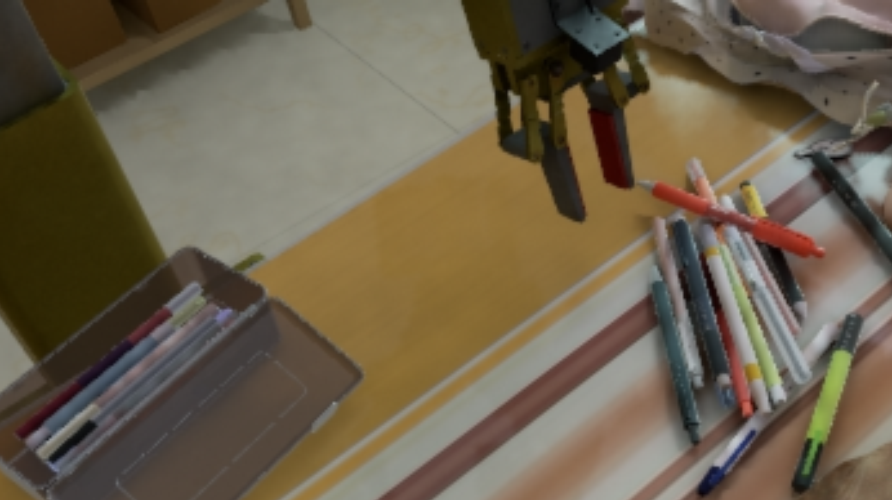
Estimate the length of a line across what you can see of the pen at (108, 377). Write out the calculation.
Real size ≈ 14.5 cm
Edges: (27, 445), (203, 299)
Size in pixels = √((203 − 27)² + (445 − 299)²) = 229 px
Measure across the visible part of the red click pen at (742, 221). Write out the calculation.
Real size ≈ 14.4 cm
Edges: (639, 180), (824, 254)
Size in pixels = √((824 − 639)² + (254 − 180)²) = 199 px
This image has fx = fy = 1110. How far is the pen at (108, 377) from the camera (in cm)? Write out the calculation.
Distance = focal length × real size / size in pixels = 1110 × 14.5 / 229 = 70.3 cm
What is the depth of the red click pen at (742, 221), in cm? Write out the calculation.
Distance = focal length × real size / size in pixels = 1110 × 14.4 / 199 = 80.3 cm
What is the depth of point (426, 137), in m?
2.068
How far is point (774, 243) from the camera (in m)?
0.744
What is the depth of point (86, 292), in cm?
96.2
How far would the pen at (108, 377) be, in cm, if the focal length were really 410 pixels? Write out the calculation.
Distance = focal length × real size / size in pixels = 410 × 14.5 / 229 = 26.0 cm
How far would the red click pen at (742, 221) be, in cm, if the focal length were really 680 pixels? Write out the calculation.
Distance = focal length × real size / size in pixels = 680 × 14.4 / 199 = 49.2 cm
